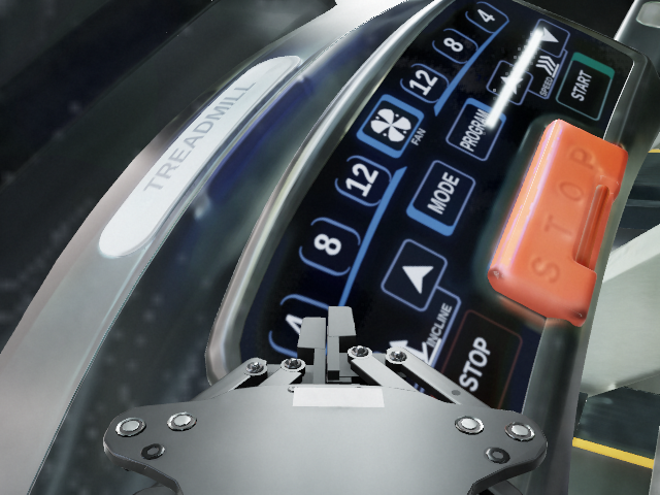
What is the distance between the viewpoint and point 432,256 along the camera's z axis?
0.26 meters

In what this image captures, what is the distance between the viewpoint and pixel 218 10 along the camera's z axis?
0.48 metres

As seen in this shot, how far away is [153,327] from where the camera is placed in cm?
29.4

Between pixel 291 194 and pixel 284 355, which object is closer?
pixel 284 355

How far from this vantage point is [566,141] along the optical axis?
299mm

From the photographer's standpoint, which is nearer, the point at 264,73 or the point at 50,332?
the point at 50,332

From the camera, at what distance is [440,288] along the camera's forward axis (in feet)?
0.82

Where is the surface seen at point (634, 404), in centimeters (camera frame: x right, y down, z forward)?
(56.8, 29.3, 107.9)

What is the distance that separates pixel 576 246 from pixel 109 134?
30.3 cm

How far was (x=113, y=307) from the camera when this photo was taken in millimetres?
292

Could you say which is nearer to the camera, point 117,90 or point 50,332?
point 50,332

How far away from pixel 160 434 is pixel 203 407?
1.1 centimetres

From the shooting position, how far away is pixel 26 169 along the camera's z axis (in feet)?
1.21

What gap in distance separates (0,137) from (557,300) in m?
0.33

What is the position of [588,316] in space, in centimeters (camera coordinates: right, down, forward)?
(12.0, 3.2, 26.8)

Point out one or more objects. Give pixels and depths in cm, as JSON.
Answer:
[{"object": "red emergency stop key", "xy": [563, 203], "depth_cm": 27.6}]

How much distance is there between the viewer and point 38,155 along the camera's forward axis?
0.37 m

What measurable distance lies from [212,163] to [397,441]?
0.26 meters
